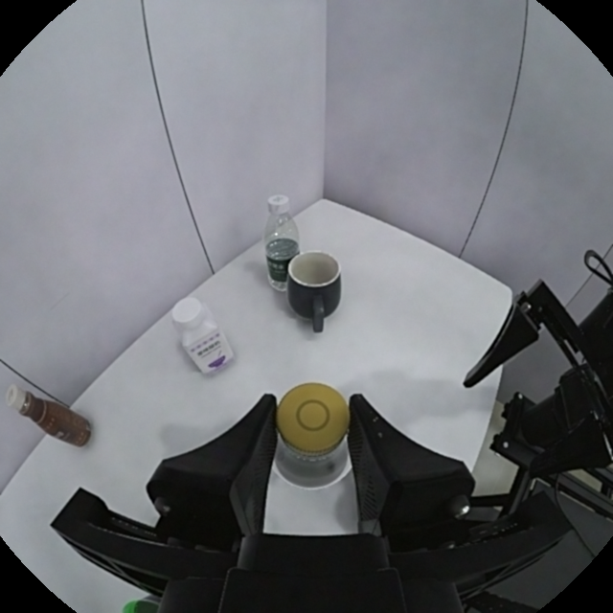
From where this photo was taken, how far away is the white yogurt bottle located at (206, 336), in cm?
31.9
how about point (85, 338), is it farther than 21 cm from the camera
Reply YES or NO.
YES
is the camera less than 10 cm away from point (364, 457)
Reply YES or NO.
YES
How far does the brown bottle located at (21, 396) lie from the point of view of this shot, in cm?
18.0
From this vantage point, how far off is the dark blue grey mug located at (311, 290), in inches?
15.0
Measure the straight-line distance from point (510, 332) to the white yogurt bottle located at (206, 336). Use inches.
12.5
